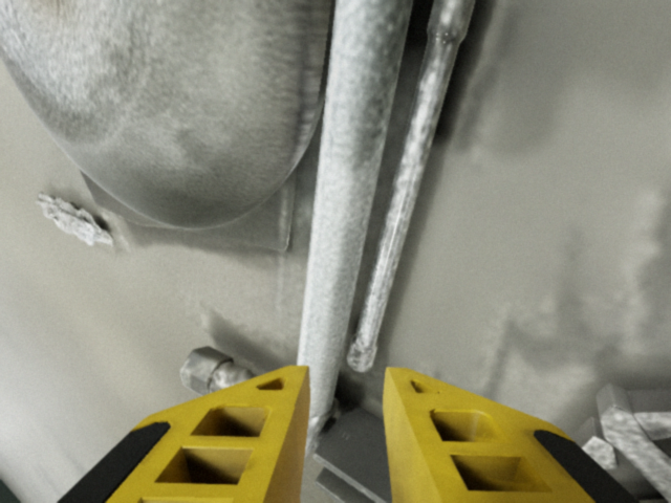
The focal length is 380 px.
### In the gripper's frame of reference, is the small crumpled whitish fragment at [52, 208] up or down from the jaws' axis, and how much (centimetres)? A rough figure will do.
Move 4 centimeters down.

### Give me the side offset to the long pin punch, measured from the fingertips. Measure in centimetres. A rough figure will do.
3 centimeters right, more or less.

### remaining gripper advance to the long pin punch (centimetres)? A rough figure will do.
6 centimeters from the fingertips.

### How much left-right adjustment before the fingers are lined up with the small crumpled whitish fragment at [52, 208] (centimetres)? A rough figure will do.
Looks like 23 centimeters left.

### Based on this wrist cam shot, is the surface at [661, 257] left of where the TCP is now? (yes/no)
No.

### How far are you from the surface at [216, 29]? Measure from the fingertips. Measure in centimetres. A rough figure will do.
It measures 11 centimeters.

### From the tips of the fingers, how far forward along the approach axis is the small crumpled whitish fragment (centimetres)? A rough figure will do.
Still 22 centimeters.

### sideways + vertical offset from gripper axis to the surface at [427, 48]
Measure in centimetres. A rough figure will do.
Just 2 centimeters right and 7 centimeters up.

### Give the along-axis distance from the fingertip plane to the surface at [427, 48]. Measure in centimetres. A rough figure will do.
7 centimeters or so.

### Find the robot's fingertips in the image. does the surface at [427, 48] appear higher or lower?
In the image, the surface at [427, 48] appears higher than the robot's fingertips.

